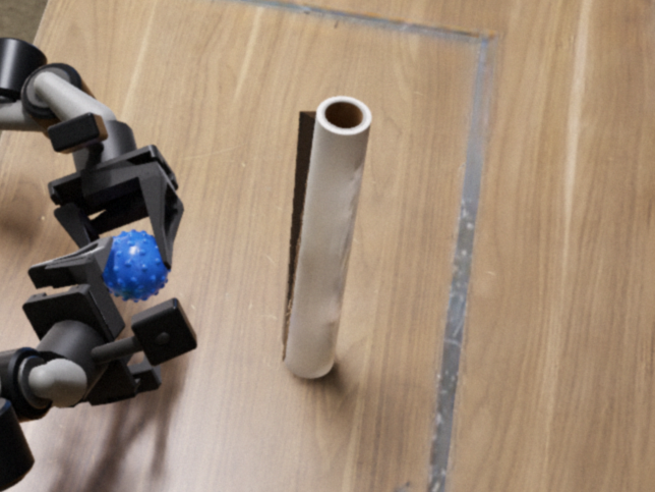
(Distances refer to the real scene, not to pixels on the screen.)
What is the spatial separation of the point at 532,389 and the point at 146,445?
361 mm

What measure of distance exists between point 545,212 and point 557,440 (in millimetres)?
288

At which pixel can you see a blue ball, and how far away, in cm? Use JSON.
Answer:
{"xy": [138, 263], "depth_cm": 196.9}

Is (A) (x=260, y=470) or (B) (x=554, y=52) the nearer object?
(A) (x=260, y=470)

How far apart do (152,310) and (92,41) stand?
0.59 meters

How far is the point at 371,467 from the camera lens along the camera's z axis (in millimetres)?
2042

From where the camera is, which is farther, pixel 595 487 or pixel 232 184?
pixel 232 184

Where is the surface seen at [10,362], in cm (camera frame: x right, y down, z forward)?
(-24.6, 9.0, 179.8)

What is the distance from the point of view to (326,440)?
2.06 meters

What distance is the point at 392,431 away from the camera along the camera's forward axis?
6.797ft

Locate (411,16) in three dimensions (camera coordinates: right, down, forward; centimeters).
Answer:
(8.9, -24.4, 246.4)

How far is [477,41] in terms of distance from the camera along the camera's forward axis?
8.029ft

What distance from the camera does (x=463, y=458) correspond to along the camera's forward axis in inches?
81.04

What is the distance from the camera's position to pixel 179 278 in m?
2.17

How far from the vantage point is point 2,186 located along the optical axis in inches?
87.84

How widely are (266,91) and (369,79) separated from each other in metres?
0.11

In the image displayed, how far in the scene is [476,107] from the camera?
2.38 metres

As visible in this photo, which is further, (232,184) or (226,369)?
(232,184)
